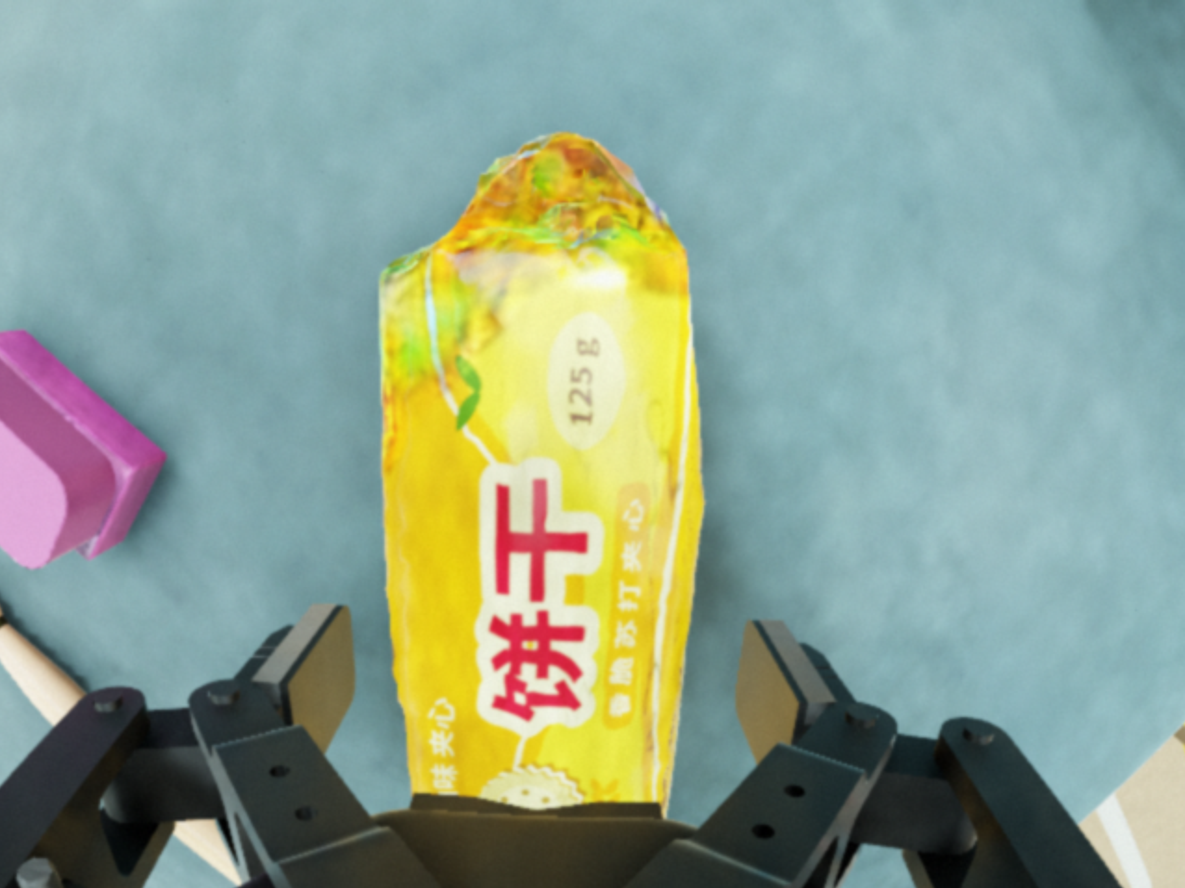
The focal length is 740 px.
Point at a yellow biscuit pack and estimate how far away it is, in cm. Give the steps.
Position in the image: (576, 578)
Edge pixels: (382, 480), (699, 472)
Size in the image = sqrt((699 - 382)^2 + (480 - 472)^2) = 317 px
Real size ≈ 5.3 cm
Depth = focal length * real size / size in the image = 740 * 5.3 / 317 = 12.4 cm
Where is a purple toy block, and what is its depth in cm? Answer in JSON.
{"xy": [86, 491], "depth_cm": 14.6}
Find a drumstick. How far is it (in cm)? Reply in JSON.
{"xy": [34, 677], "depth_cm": 18.3}
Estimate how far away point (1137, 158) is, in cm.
14.7
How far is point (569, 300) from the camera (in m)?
0.11
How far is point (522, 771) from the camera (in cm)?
13.7
